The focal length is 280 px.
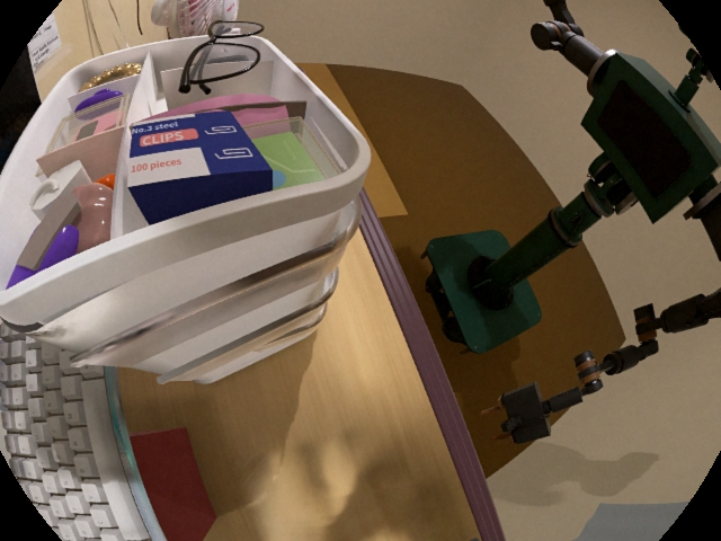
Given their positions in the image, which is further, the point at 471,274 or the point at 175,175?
the point at 471,274

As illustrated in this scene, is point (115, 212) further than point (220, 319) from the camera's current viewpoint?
No

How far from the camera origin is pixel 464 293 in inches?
40.25

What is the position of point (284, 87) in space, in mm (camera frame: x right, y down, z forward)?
(-56, -134, 167)

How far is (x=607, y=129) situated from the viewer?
40.9cm

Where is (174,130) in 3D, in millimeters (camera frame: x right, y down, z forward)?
(-71, -53, 79)

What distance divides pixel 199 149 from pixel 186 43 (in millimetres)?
214

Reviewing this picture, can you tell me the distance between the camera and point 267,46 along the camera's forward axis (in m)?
0.173

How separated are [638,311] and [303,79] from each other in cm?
93.1

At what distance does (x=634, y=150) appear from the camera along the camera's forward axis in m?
0.357

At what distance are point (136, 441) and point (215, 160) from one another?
0.203m

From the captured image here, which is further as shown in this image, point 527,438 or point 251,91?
point 527,438

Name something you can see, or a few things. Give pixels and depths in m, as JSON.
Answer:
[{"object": "black eyeglasses", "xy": [220, 59], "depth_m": 0.120}, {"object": "pink strip", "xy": [237, 98], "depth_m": 0.121}]

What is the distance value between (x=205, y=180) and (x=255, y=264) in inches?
1.91

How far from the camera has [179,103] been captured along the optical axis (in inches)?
6.09

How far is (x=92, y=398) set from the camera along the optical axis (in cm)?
10.7

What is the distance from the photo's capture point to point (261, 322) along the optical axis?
18.9 centimetres

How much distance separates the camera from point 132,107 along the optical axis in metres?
0.096
